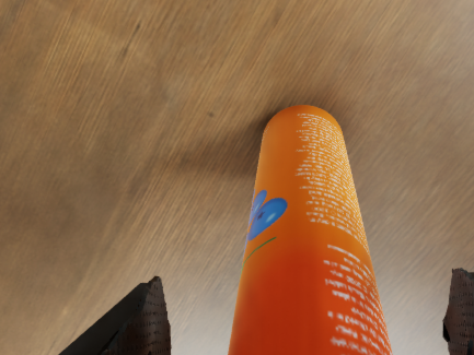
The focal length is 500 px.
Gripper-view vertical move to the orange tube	Up.
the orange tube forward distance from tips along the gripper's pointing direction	1.1 cm.
